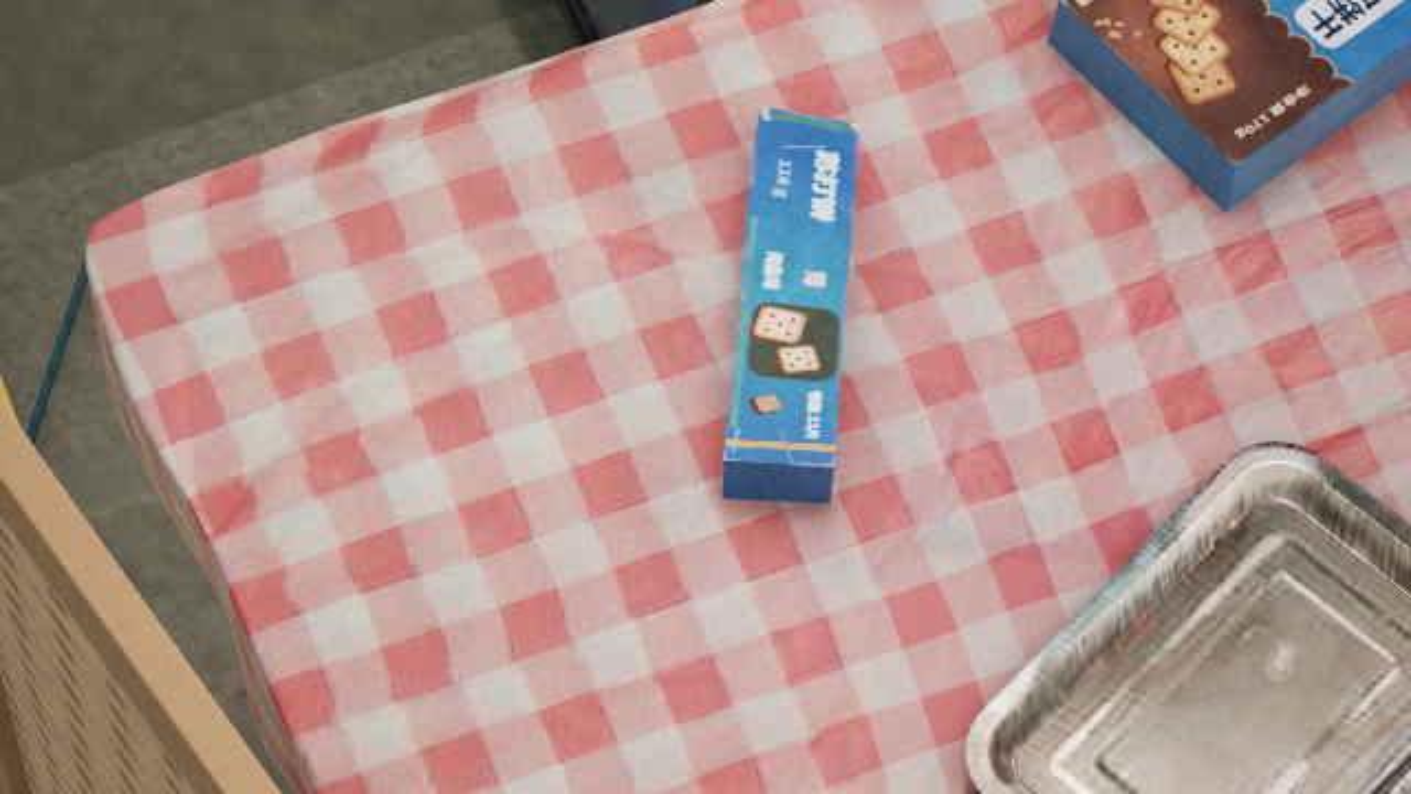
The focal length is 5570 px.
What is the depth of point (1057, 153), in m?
2.936
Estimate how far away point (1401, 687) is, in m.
2.786
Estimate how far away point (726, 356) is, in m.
2.873
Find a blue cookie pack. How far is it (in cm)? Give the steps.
Location: (816, 179)
Opposite edges: (739, 302), (843, 310)
Apparent size = √((843 - 739)² + (310 - 302)²) = 104 px
Real size ≈ 5.4 cm
Distance = focal length · real size / apparent size = 5570 · 5.4 / 104 = 289.2 cm
